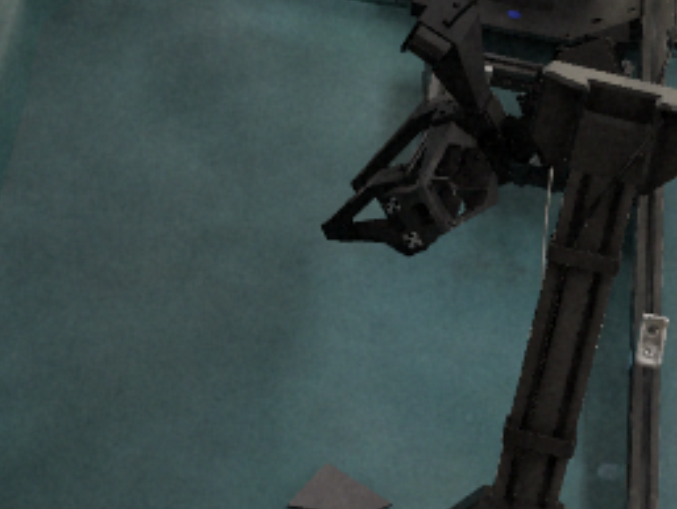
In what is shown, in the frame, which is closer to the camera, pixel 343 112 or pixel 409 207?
pixel 409 207

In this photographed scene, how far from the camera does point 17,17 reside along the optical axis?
8.717ft

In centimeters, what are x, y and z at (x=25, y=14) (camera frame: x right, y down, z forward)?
(-25.2, -19.3, 268.8)

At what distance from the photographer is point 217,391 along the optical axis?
238.5cm

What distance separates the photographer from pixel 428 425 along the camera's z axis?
2.393 metres

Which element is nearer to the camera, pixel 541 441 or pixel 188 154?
pixel 541 441

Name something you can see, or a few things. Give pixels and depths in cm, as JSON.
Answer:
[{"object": "plate", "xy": [351, 494], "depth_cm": 231.4}]

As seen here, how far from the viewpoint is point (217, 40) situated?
2.747 m

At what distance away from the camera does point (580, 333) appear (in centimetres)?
198.7

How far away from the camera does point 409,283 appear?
8.285ft

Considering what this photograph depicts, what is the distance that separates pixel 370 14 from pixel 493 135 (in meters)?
0.497

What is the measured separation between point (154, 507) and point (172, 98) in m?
0.493

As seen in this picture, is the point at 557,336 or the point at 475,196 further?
the point at 475,196

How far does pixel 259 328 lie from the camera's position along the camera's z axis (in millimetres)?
2451

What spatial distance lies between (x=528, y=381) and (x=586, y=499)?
1.261 ft

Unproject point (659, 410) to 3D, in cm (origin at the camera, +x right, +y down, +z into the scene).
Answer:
(23.0, 11.1, 239.2)

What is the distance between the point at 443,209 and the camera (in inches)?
91.31

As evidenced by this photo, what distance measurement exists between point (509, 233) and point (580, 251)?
0.636 meters
